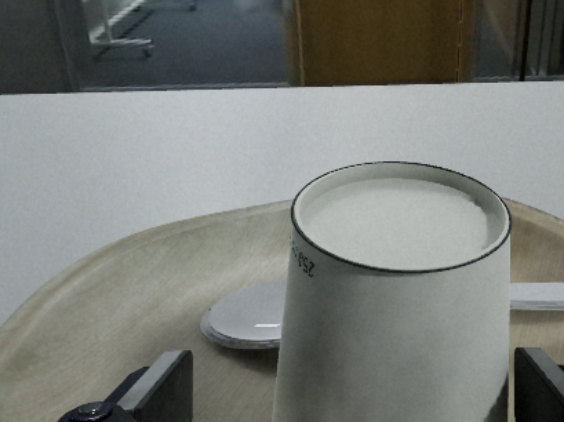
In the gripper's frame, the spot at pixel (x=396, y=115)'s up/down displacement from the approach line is 8.8 cm up.
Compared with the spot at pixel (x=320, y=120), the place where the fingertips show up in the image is lower.
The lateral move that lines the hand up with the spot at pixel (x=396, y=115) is 4.1 cm to the right.
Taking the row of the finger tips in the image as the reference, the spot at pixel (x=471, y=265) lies above it.
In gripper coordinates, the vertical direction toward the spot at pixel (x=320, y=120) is up.
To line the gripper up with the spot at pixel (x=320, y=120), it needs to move 3.4 cm to the left.
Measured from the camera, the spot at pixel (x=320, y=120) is 57.6 cm away.
